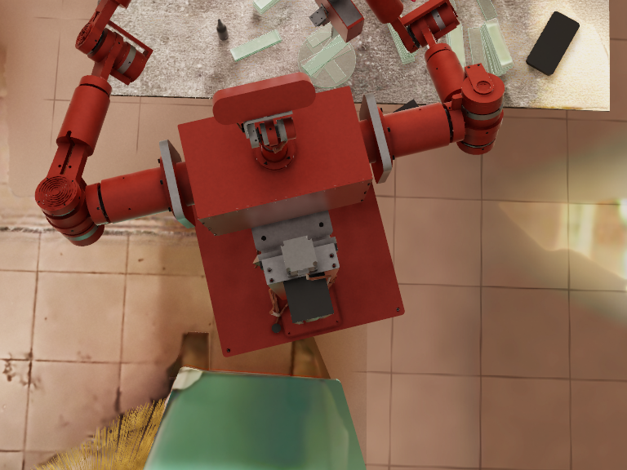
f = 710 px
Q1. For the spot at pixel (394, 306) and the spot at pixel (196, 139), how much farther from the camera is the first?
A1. 94 cm.

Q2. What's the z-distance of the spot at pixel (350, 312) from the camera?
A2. 215 cm.

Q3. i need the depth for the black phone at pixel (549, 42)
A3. 171 cm.

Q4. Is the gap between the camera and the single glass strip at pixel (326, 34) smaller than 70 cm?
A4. No.

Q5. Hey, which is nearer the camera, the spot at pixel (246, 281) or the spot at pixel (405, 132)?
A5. The spot at pixel (405, 132).

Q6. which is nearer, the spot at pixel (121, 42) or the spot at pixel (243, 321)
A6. The spot at pixel (121, 42).

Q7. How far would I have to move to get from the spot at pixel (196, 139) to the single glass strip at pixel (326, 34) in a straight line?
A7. 60 cm.

